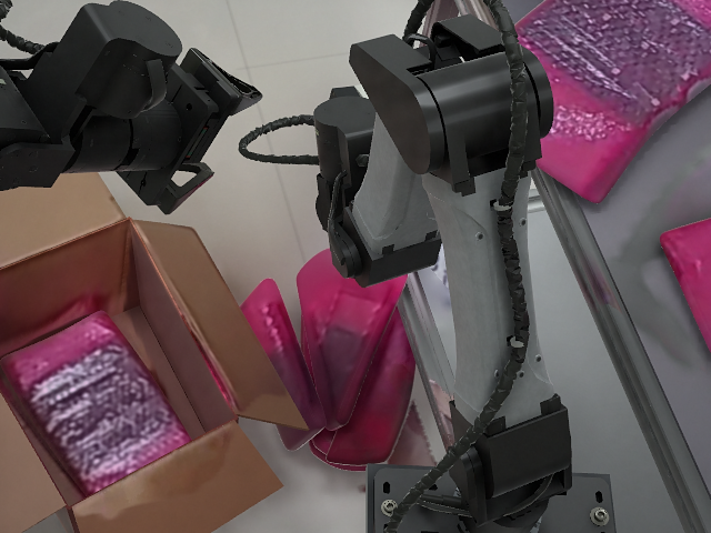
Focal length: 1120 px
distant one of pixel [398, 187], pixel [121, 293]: Pixel [121, 293].
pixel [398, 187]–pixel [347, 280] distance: 37.8 inches.
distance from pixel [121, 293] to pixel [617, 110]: 38.0 inches.
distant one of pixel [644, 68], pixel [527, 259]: Pixel [644, 68].
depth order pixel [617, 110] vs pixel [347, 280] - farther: Pixel [347, 280].
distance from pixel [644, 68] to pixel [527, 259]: 19.6 inches.
